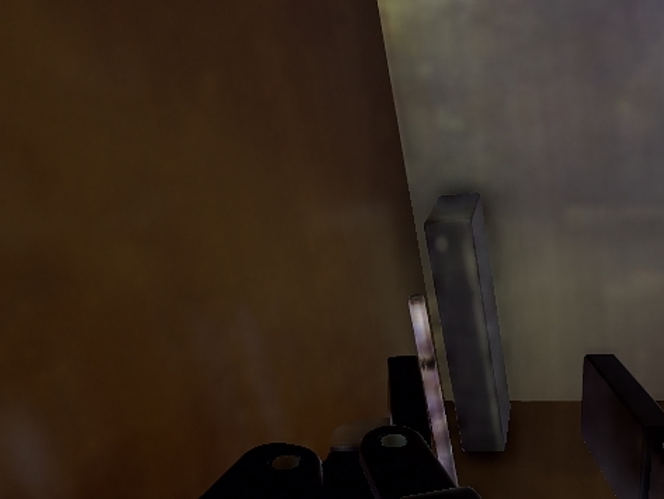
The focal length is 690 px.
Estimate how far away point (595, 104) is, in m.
0.319
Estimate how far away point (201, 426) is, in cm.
16.2
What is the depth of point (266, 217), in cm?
20.1
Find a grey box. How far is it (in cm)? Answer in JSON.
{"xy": [483, 345], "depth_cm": 32.7}
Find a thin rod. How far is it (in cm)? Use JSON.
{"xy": [428, 368], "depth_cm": 22.6}
